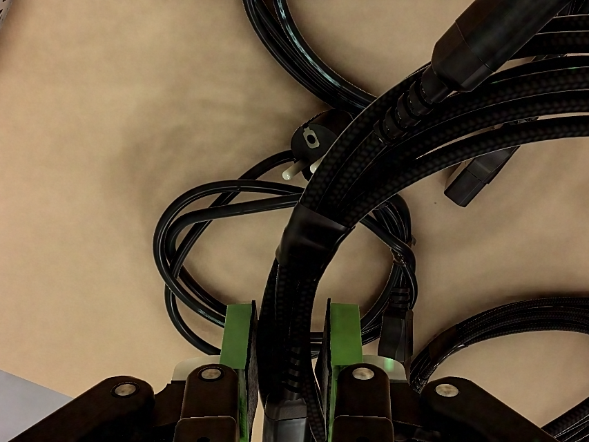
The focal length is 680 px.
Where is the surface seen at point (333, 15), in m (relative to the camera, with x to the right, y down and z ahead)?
(0.020, -0.104, 0.344)

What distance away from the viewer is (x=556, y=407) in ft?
1.561

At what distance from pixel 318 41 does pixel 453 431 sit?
250 mm

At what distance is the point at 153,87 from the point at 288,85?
7.2cm

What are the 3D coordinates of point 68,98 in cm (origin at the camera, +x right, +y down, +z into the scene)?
(-12.2, -6.6, 37.0)

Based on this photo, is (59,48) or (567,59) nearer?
(567,59)

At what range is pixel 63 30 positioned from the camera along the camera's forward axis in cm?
35.2

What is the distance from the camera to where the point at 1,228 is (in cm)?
41.3

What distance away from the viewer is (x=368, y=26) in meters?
0.346

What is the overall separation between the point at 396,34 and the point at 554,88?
21.3 centimetres

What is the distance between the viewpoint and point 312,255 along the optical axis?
0.168 metres

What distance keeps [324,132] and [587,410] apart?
171 millimetres

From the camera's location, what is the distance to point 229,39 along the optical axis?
351 millimetres

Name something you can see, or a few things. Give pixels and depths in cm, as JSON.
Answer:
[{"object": "black coiled power cable", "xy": [311, 149], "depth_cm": 34.4}]

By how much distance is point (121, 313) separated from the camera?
44.3cm

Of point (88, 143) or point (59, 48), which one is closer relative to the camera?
point (59, 48)

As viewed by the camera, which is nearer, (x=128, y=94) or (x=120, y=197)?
(x=128, y=94)

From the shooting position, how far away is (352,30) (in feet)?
1.140
